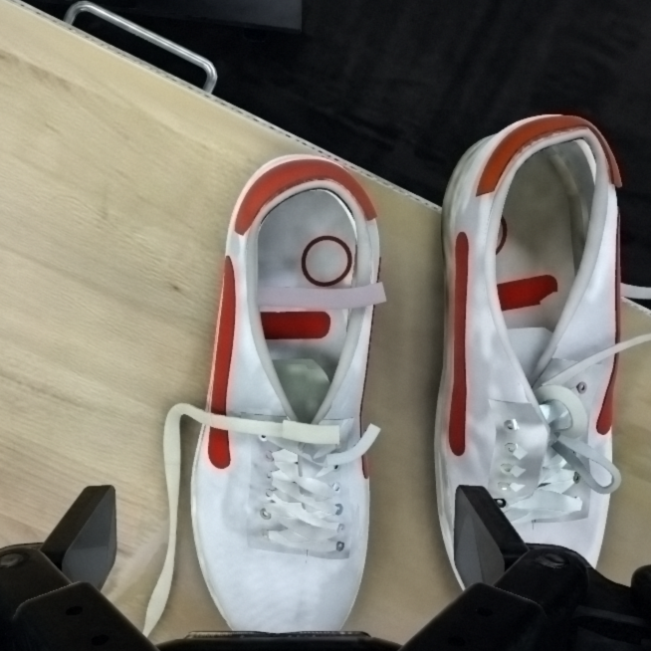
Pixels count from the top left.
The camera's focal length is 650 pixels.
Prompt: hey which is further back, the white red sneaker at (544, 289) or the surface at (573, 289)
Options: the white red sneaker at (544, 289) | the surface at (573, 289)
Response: the white red sneaker at (544, 289)

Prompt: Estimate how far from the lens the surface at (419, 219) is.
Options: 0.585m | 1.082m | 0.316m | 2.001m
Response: 0.316m

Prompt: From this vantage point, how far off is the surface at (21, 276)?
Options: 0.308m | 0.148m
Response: 0.308m

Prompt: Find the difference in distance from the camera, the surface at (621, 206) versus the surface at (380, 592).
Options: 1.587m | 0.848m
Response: 0.848m

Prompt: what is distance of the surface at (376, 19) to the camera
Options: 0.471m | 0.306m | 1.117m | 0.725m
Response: 1.117m

